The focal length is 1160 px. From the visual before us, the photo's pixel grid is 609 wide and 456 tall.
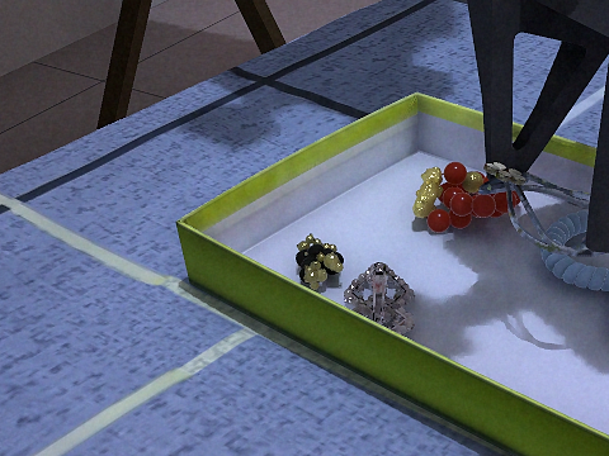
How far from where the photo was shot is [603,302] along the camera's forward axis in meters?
0.454

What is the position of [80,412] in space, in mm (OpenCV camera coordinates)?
(-80, 66, 416)

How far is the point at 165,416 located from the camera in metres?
0.411

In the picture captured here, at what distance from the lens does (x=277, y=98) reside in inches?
25.12

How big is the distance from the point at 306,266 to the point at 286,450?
3.95 inches

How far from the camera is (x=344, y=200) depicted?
0.536m

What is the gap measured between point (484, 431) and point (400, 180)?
0.604 feet

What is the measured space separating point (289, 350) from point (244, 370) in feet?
0.070

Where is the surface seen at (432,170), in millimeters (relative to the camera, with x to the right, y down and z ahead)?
(56, -25, 508)

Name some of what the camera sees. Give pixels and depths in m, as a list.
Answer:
- beaded accessory [325, 259]: 0.471 m
- flower hair accessory [518, 181]: 0.433 m
- red bead bracelet [449, 196]: 0.506 m
- beaded hair clip [381, 308]: 0.440 m

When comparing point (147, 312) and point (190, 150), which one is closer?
point (147, 312)

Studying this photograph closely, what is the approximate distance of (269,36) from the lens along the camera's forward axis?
1.372 meters

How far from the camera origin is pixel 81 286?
48.8 centimetres

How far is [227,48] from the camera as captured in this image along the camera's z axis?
196.6cm

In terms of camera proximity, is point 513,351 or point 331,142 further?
point 331,142

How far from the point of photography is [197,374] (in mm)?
432

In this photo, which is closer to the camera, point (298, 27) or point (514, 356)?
point (514, 356)

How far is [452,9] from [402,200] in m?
0.246
